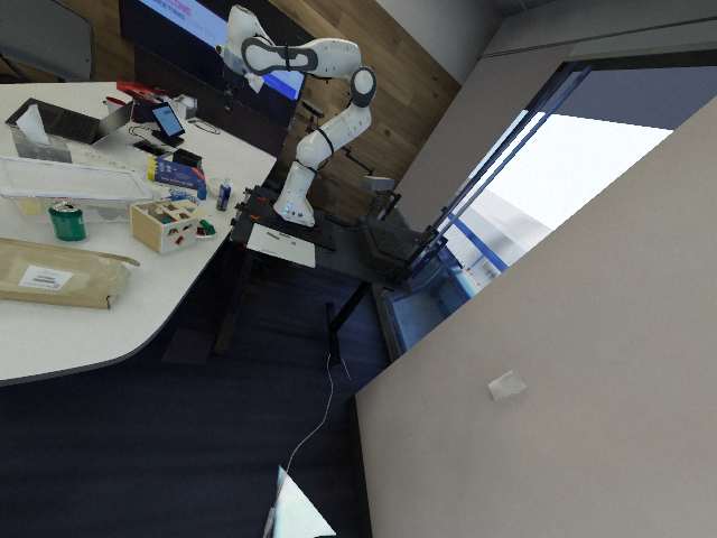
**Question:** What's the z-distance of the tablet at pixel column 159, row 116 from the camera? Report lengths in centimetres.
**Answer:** 133.6 cm

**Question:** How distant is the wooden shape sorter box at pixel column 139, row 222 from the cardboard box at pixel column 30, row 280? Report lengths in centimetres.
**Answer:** 31.9 cm

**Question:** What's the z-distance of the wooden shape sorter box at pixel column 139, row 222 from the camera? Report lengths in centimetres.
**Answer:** 79.7 cm

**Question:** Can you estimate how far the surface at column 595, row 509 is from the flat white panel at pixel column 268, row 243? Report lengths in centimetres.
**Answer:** 126.8 cm

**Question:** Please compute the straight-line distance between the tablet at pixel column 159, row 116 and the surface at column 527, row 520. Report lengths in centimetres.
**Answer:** 246.1 cm

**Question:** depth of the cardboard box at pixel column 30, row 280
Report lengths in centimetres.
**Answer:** 54.9 cm

